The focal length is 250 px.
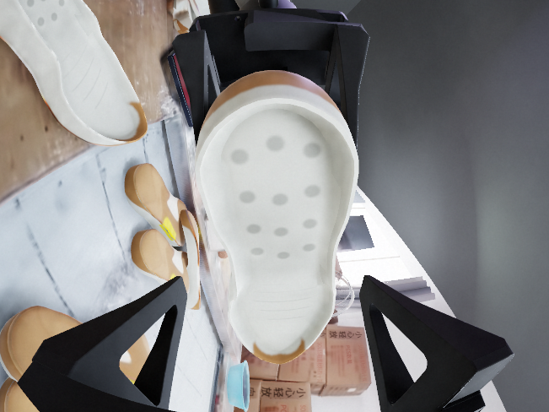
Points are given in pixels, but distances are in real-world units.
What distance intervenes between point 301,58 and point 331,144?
0.325ft

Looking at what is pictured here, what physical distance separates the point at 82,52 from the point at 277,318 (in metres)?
0.320

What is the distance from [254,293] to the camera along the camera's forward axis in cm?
18.9

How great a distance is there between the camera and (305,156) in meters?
0.106

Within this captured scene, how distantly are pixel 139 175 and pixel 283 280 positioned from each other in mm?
288

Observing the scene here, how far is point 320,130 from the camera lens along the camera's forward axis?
0.322ft

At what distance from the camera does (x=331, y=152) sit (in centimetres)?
10.4

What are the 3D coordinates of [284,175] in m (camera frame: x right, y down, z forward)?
(0.005, -0.014, 0.112)

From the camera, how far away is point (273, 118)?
0.310 feet

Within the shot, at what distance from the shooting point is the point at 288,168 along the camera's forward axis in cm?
10.9

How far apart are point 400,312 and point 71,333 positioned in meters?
0.109

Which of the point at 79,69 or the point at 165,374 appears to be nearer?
the point at 165,374

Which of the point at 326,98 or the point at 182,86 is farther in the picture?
the point at 182,86

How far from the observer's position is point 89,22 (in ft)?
0.439

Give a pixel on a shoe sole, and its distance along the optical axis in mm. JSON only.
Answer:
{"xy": [88, 104], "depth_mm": 172}

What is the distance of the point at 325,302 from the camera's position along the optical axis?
20.3 cm

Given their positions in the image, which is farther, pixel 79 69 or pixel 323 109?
pixel 79 69

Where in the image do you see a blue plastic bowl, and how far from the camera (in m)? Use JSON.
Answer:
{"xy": [241, 375], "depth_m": 0.767}

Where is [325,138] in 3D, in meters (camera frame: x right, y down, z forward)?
(0.022, -0.029, 0.100)
